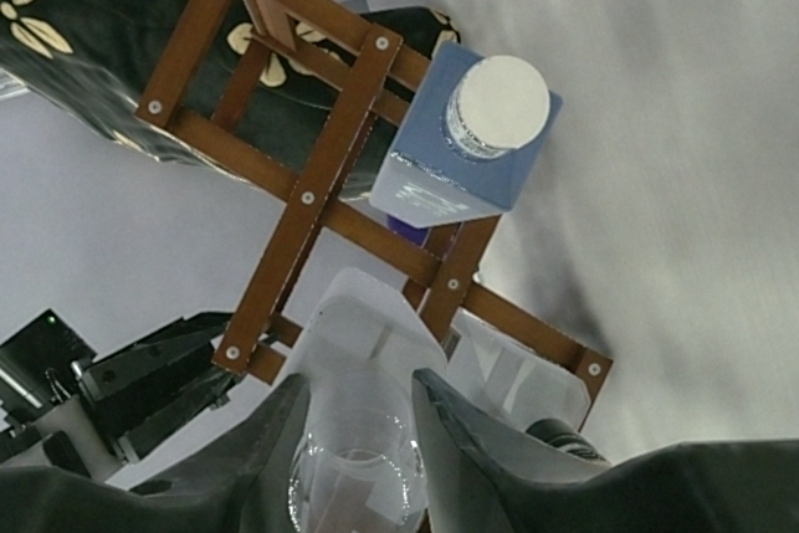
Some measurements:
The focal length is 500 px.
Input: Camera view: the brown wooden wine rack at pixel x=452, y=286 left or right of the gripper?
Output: right
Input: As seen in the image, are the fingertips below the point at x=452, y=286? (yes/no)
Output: Yes.
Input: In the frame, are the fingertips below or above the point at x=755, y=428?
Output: Above.
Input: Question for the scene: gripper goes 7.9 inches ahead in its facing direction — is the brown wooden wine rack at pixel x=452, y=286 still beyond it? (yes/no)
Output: No.
